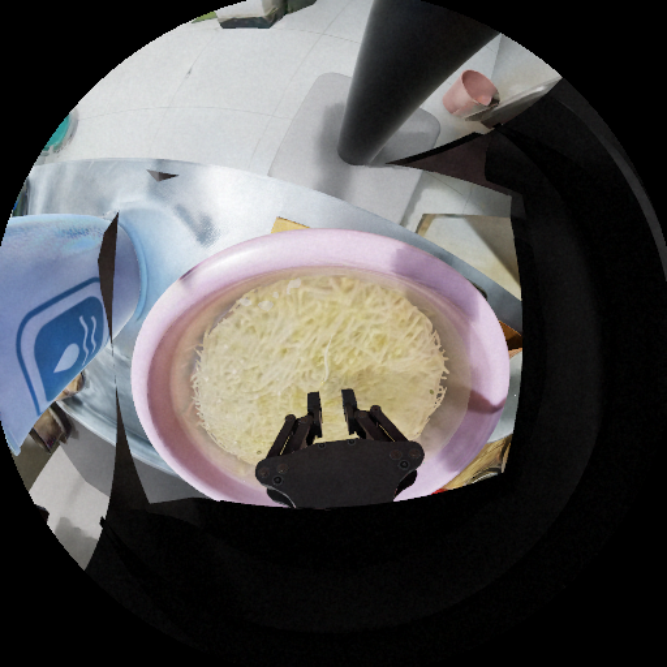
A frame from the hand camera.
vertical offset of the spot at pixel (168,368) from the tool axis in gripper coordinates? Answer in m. Up by 0.021 meters
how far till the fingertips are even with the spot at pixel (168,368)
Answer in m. About 0.010 meters
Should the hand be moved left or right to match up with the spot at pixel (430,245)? Right
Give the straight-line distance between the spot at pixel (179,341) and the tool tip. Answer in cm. About 12.6 centimeters
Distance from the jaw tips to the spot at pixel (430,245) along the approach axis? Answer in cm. About 11.3 centimeters
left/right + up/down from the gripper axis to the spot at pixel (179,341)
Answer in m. Left by 0.117 meters, up by 0.044 meters
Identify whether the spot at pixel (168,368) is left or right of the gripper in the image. Left
